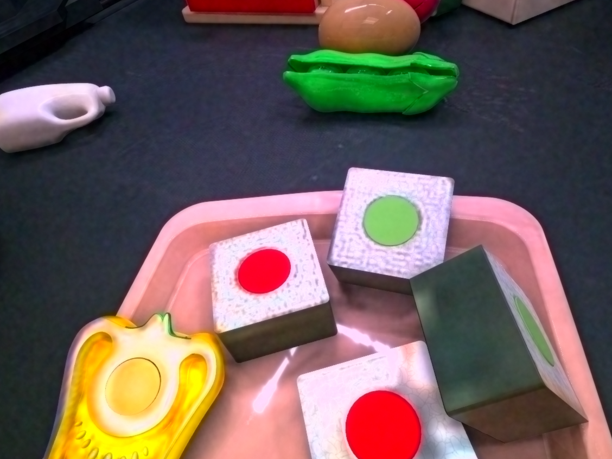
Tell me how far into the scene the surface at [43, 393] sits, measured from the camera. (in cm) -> 15.3
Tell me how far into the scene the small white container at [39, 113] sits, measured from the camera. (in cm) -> 24.7
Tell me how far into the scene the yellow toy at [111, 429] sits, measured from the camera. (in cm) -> 11.9
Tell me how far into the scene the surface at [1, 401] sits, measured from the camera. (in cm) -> 15.3
